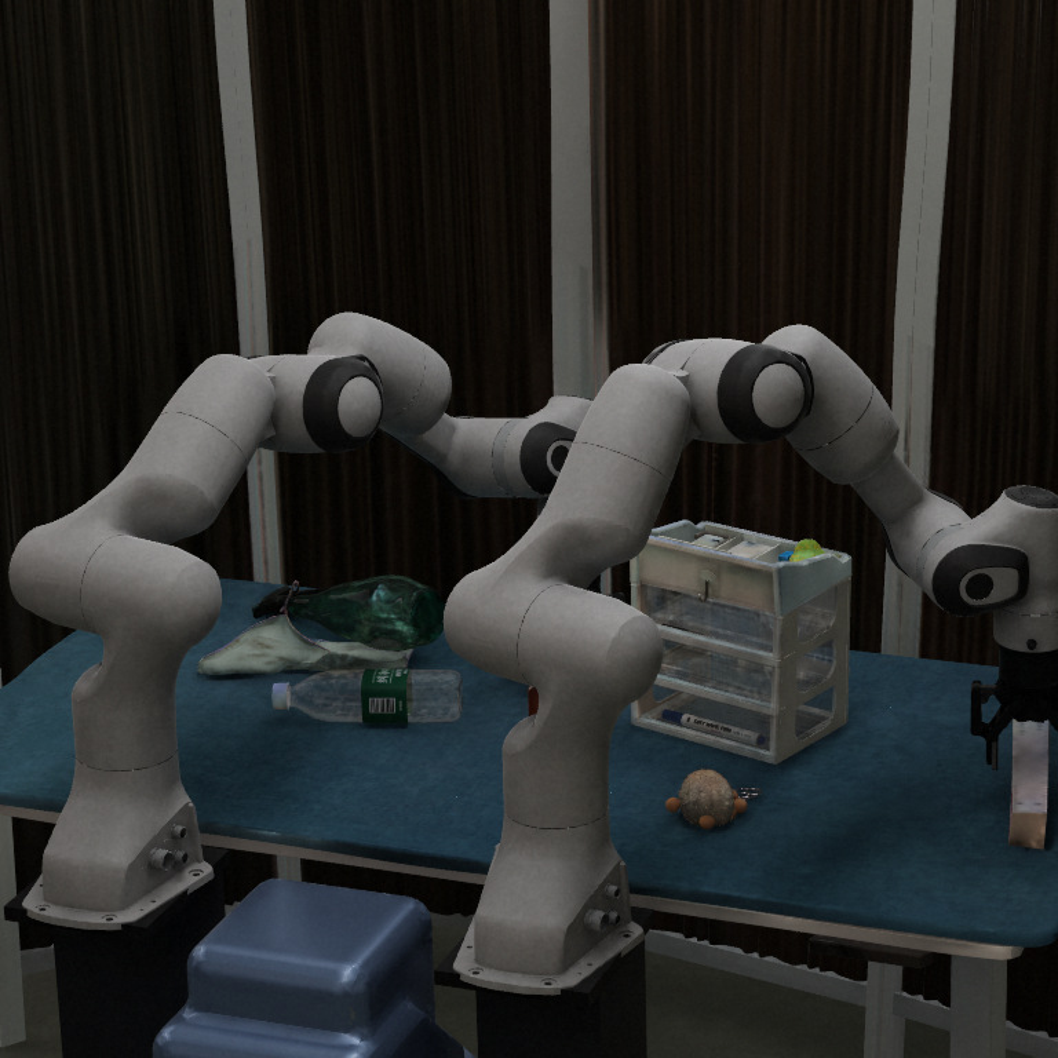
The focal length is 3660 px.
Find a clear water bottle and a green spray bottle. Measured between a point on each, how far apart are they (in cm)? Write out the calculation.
Clear water bottle: pixel (389, 688), depth: about 439.9 cm
Green spray bottle: pixel (398, 615), depth: about 456.0 cm
Difference across the image: about 8.4 cm
Depth difference = 456.0 - 439.9 = 16.1 cm
Straight-line distance = sqrt(difference across the image^2 + depth difference^2) = sqrt(8.4^2 + 16.1^2) = 18.2 cm
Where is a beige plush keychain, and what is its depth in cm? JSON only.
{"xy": [712, 806], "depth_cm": 412.4}
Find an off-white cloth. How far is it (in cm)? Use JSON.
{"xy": [265, 652], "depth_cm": 458.0}
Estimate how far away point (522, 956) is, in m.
3.753
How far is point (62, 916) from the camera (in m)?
3.900
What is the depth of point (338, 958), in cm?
377.4
